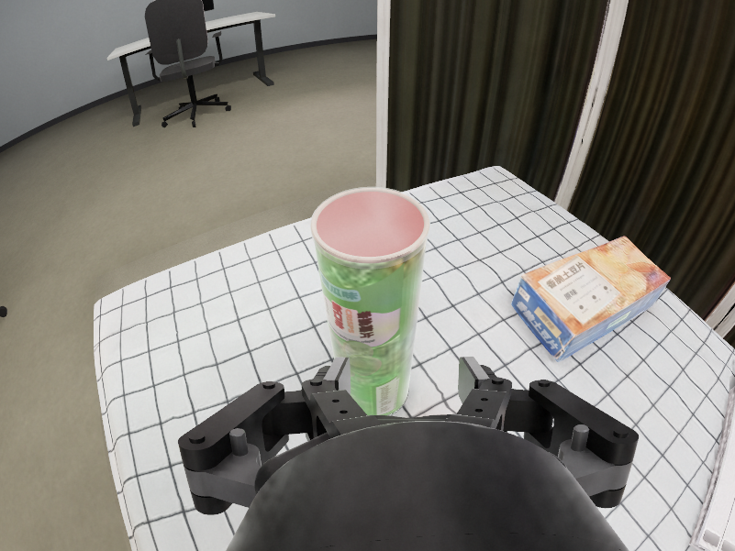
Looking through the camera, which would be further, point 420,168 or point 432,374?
point 420,168

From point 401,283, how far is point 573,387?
0.26 m

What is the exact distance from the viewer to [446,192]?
594 mm

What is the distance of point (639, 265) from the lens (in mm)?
388

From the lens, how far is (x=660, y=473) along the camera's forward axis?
256 millimetres

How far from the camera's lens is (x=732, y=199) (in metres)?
0.45

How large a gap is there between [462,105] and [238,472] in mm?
861

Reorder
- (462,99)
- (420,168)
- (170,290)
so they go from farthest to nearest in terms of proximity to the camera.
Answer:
(420,168), (462,99), (170,290)

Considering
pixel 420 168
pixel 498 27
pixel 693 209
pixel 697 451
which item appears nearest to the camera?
pixel 697 451

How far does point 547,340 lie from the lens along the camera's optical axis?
37.2 centimetres

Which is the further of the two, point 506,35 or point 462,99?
point 462,99

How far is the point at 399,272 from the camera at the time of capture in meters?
0.20

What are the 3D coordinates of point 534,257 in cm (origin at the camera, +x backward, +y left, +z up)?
(-48.1, -22.8, 2.4)

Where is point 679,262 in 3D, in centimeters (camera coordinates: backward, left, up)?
(-60.4, -65.7, 2.2)

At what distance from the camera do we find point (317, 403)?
116mm

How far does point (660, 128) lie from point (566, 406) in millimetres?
780

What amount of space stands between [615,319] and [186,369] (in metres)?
0.48

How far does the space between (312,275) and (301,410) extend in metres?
0.33

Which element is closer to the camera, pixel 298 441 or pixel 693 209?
pixel 298 441

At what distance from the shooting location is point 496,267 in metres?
0.46

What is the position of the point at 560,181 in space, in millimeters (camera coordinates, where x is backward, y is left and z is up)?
(-884, -507, 247)

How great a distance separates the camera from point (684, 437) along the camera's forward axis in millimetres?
276

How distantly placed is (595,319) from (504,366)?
4.30 inches
